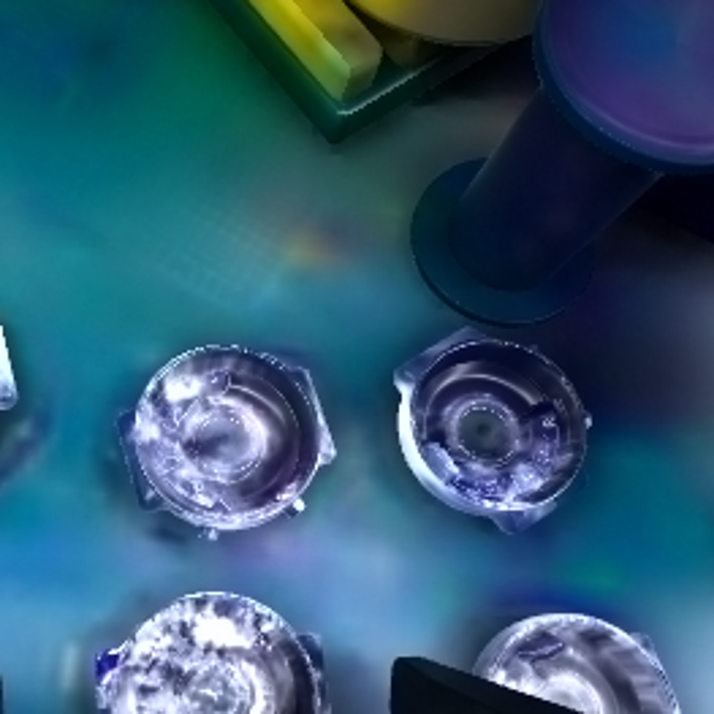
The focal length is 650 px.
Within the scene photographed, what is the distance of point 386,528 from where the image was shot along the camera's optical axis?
16.6 cm

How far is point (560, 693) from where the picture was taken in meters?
0.157

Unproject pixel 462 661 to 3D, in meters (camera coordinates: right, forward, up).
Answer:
(0.024, 0.157, -0.075)

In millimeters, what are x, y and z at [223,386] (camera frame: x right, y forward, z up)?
(-35, 163, -9)

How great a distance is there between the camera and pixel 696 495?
0.195m

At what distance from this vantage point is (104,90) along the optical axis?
19.5 centimetres

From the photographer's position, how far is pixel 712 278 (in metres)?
0.226

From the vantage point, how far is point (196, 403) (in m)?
0.157

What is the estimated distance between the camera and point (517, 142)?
0.173 metres

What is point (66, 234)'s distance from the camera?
17.3cm

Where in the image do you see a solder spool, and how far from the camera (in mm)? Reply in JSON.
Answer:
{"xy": [677, 66], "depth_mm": 155}
